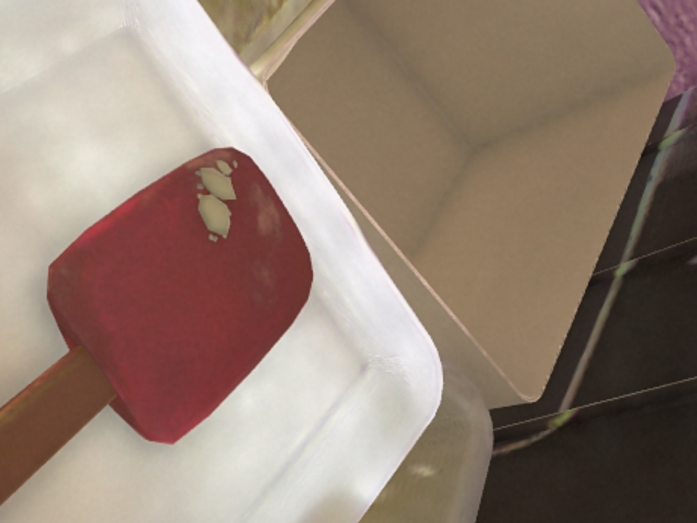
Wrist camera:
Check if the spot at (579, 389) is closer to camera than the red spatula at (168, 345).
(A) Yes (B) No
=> B
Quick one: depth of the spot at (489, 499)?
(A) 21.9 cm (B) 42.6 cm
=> B
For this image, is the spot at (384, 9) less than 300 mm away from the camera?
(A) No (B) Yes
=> A
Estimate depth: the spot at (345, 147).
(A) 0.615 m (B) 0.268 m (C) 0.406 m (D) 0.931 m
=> A
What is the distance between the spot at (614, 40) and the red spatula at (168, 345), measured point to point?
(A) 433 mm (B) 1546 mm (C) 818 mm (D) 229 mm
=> A
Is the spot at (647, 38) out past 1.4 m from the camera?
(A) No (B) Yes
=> A
